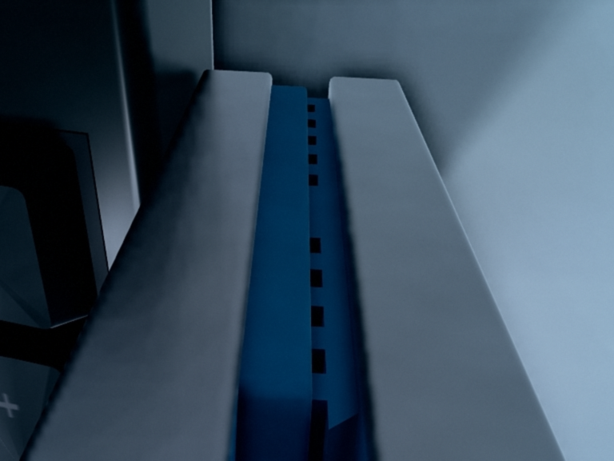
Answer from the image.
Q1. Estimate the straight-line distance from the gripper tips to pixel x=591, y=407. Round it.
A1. about 4 centimetres

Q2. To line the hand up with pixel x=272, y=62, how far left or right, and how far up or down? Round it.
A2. left by 0 centimetres, up by 1 centimetre

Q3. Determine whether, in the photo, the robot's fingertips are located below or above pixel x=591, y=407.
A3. above

